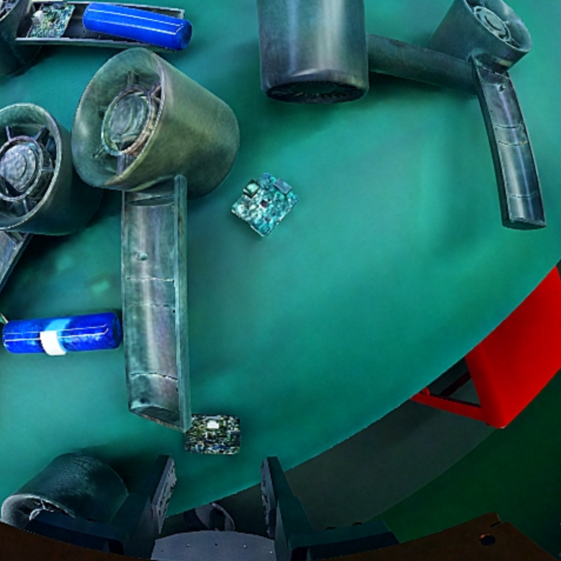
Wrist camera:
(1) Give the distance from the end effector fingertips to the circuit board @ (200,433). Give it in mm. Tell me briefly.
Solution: 24 mm, roughly.
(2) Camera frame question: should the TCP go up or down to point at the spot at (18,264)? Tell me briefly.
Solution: In the picture, up.
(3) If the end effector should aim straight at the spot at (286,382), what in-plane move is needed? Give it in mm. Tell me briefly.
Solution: Shift it 33 mm to the right and 37 mm up.
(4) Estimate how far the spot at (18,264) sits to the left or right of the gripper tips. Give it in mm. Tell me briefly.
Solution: It's 111 mm to the left.
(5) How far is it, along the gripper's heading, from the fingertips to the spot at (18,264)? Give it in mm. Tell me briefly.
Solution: 23 mm.
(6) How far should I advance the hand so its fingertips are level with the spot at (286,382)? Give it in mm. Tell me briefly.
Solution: 23 mm from the fingertips.
